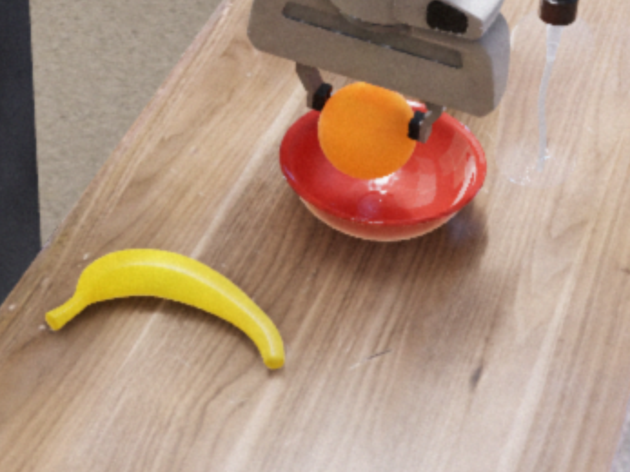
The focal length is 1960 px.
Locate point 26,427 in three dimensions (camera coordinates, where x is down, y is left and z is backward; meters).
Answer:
(0.133, 0.200, -1.375)

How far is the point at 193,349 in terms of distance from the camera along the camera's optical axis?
1.442 meters

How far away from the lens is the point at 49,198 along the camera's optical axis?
2909mm

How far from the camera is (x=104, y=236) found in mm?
1534

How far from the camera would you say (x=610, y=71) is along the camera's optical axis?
5.709 feet

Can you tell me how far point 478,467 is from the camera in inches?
53.74

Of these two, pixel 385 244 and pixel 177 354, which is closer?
pixel 177 354

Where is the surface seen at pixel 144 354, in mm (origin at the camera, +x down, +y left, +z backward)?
(86, 124, -1435)

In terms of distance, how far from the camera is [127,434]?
137.4 cm

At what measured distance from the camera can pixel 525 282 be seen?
1.516 m

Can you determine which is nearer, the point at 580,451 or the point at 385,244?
the point at 580,451

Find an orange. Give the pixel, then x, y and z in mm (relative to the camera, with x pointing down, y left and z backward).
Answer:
[374, 115], at (-92, -46, -1487)

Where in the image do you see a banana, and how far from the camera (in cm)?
(186, 287), 145.8 cm

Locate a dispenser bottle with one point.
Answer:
[543,131]

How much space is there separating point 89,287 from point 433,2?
33.1 cm

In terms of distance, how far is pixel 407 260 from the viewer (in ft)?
5.018

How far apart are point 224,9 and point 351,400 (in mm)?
507

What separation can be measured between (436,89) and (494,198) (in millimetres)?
172

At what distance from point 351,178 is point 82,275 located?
0.817 ft
